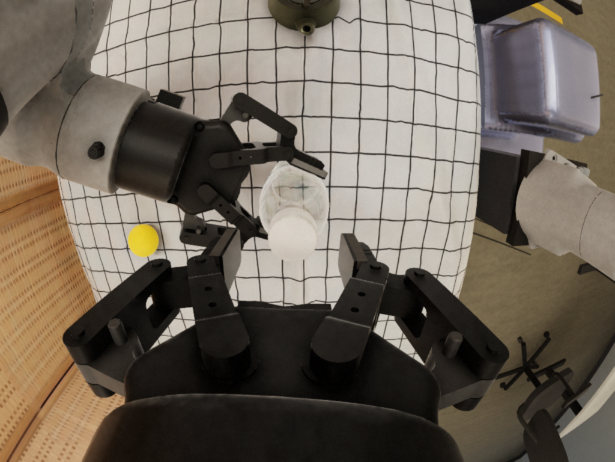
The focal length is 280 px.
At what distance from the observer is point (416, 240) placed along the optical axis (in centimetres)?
40.8

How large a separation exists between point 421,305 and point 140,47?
1.490 feet

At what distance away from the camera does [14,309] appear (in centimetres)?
38.2

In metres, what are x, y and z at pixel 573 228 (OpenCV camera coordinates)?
(0.373, -0.004, 0.258)

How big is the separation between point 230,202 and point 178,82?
9.06 inches

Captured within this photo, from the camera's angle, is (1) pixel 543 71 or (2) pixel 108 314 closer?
(2) pixel 108 314

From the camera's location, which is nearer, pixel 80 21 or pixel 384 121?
pixel 80 21

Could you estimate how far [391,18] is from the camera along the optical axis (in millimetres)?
286

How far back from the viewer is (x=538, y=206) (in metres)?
0.328

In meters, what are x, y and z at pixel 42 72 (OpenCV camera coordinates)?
(-0.141, -0.084, 0.080)

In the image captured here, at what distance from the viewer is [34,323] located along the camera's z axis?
44.7cm

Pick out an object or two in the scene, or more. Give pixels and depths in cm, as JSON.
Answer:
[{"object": "yellow ball", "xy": [140, 233], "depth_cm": 35.2}, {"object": "dark green kettle", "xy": [305, 25], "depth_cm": 25.7}]

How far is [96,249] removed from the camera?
40.2 centimetres

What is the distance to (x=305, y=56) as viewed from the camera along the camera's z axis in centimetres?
30.6

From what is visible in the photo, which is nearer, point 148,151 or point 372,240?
point 148,151

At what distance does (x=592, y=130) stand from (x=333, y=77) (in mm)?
533

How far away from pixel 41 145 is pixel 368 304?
0.225 metres

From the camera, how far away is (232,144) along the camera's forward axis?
203mm
